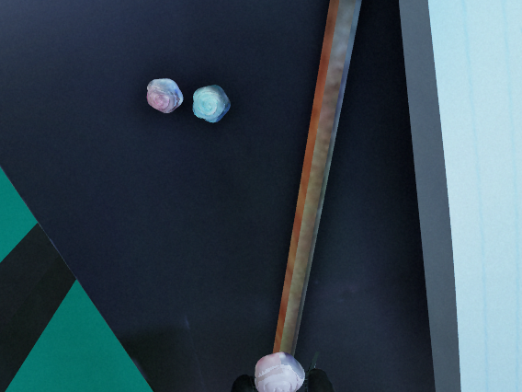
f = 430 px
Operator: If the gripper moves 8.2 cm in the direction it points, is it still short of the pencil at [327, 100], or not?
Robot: No
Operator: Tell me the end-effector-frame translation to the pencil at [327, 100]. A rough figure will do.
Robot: The gripper should go 1 cm right, 5 cm up and 5 cm forward.
